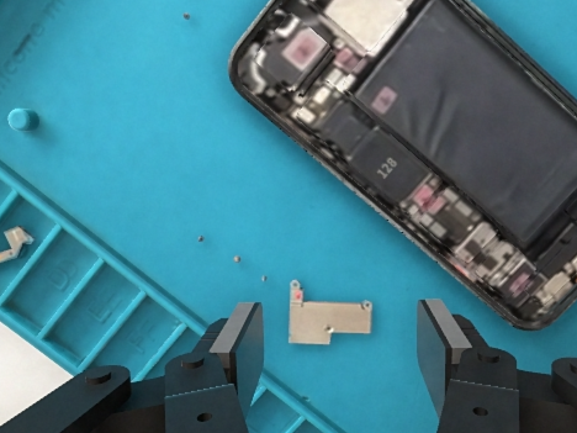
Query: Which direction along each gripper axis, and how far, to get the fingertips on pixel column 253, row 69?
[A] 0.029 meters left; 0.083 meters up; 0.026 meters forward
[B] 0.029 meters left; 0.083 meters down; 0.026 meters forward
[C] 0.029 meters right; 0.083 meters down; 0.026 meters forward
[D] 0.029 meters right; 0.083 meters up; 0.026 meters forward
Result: [A]
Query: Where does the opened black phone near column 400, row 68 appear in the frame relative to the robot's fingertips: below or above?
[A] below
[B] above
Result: [B]
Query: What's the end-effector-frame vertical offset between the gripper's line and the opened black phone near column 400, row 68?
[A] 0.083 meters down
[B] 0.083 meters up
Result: [B]
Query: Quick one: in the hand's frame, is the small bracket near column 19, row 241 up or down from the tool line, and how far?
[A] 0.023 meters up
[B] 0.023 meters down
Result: [A]
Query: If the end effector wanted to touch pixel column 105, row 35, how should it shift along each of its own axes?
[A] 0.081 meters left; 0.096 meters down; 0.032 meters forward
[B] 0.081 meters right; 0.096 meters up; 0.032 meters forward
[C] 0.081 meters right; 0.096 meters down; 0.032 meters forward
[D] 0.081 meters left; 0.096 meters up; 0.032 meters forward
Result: [D]
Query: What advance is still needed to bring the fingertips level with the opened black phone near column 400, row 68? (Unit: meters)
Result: 0.023 meters
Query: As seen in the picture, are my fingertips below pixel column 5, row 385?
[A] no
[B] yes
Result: [A]
